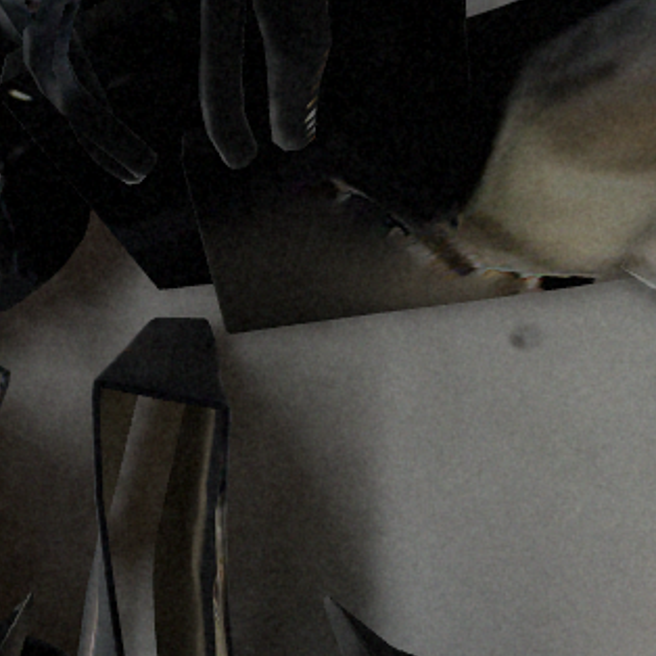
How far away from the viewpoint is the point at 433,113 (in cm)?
25.0

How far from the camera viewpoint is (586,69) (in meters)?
0.249

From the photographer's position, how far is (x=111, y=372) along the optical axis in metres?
0.151

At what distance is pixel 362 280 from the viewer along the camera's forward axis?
1.049 ft

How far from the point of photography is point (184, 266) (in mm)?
351

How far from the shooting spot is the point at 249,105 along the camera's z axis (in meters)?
0.239

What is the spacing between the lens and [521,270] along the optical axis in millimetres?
321

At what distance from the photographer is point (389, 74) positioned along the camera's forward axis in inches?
9.08

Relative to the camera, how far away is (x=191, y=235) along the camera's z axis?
322 millimetres
